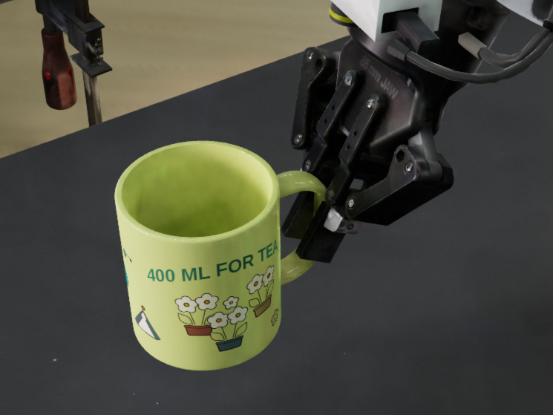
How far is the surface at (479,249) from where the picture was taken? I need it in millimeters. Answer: approx. 956 millimeters
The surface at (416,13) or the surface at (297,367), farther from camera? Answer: the surface at (297,367)
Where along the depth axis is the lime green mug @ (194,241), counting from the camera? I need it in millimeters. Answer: approx. 704 millimeters
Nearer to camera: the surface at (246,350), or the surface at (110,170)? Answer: the surface at (246,350)
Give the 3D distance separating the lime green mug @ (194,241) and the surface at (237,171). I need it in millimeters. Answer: approx. 77 millimeters
